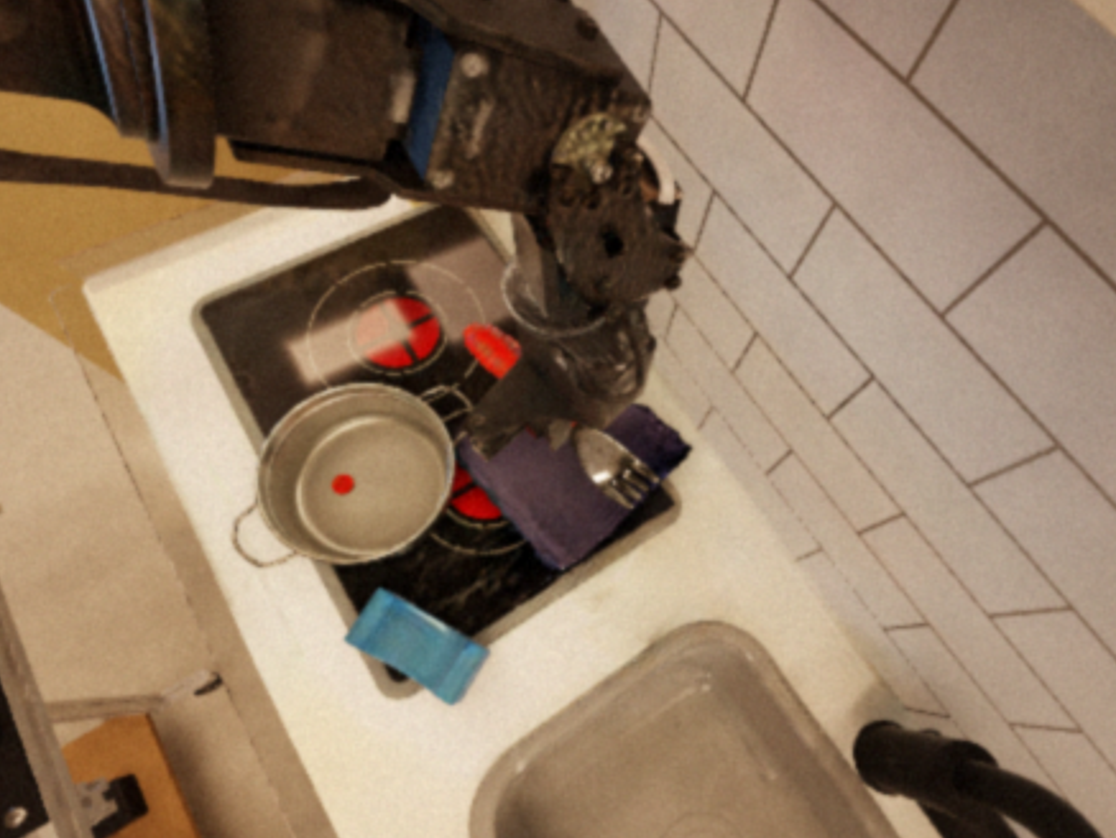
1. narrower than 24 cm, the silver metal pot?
Yes.
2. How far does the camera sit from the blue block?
Roughly 27.5 cm.
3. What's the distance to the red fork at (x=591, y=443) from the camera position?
Roughly 28.4 cm.
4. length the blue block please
Roughly 6.4 cm.
